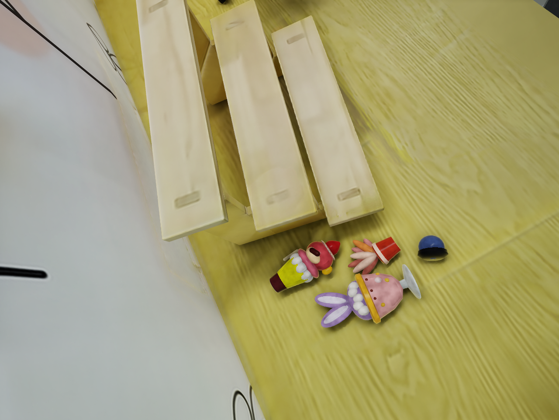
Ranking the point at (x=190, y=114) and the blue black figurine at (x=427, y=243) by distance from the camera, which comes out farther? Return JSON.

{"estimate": "blue black figurine at (x=427, y=243)"}

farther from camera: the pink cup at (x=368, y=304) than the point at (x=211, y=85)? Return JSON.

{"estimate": false}

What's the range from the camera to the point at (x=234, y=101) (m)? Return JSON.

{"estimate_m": 0.347}

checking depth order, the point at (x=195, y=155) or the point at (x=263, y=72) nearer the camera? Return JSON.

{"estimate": "point at (x=195, y=155)"}

